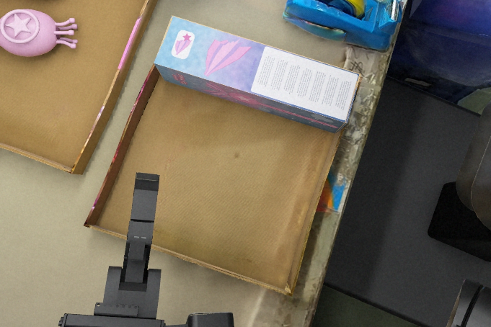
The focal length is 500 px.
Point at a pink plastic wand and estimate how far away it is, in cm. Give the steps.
Position in the image: (14, 39)
Edge pixels: (38, 11), (38, 55)
Size in the image = 55 - 11 = 44 px
Real size: about 7.5 cm
Depth = focal length * real size / size in the image = 500 * 7.5 / 44 = 85.2 cm
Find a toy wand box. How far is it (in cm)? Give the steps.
Position in the image: (287, 80)
Edge pixels: (160, 45), (352, 105)
Size in the image = sqrt((352 - 160)^2 + (105 - 45)^2) = 201 px
Real size: about 31.8 cm
Depth = focal length * real size / size in the image = 500 * 31.8 / 201 = 79.1 cm
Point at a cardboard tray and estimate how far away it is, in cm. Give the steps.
Position in the image: (264, 185)
Edge pixels: (117, 145), (315, 209)
Size in the image = sqrt((315 - 117)^2 + (209 - 145)^2) = 208 px
Real size: about 34.9 cm
Depth = focal length * real size / size in the image = 500 * 34.9 / 208 = 83.9 cm
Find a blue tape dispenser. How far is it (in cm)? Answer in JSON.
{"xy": [342, 19], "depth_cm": 85.5}
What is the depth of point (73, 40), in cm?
89.7
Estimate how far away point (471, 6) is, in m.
1.020
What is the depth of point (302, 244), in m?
0.811
